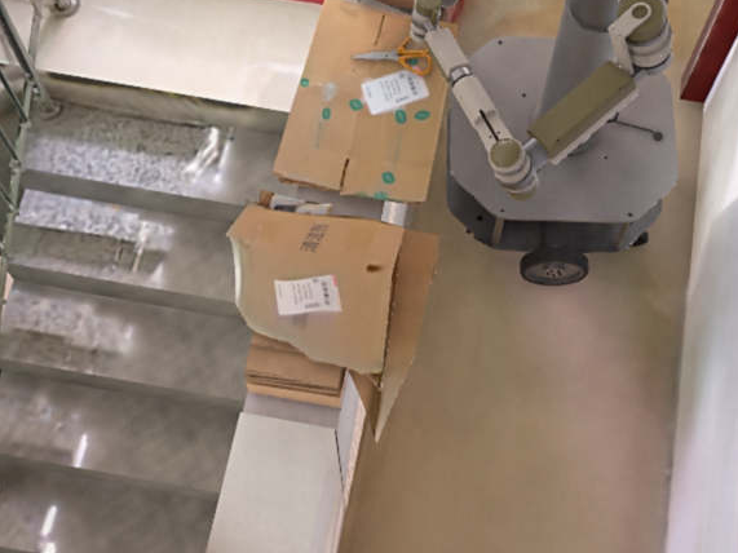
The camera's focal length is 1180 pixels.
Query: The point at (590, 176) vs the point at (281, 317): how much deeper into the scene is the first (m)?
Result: 0.81m
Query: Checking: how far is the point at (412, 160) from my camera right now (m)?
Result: 2.58m
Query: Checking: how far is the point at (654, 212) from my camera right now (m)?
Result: 3.35m
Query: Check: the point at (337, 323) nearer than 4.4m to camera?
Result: yes
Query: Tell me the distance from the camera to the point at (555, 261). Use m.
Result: 3.25m
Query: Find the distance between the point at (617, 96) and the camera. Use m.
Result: 2.17m
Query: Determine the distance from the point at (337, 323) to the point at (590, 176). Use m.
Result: 1.12m
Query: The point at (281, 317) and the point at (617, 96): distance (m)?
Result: 0.78m
